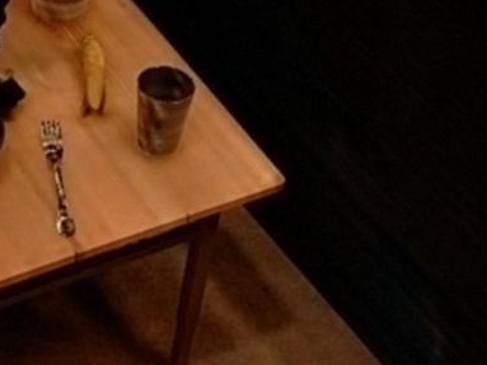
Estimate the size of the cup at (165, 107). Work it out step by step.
Actual span ≈ 11.8 cm
Opposite edges: (163, 158), (167, 66)
Span in the image = √((167 − 163)² + (158 − 66)²) = 92 px
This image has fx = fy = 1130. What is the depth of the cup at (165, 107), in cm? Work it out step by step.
Depth = focal length × actual span / span in the image = 1130 × 11.8 / 92 = 144.9 cm
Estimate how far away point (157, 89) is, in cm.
143.0
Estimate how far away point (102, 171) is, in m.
1.407
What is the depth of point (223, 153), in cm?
146.7
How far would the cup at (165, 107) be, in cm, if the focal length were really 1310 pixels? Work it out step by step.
Depth = focal length × actual span / span in the image = 1310 × 11.8 / 92 = 168.0 cm
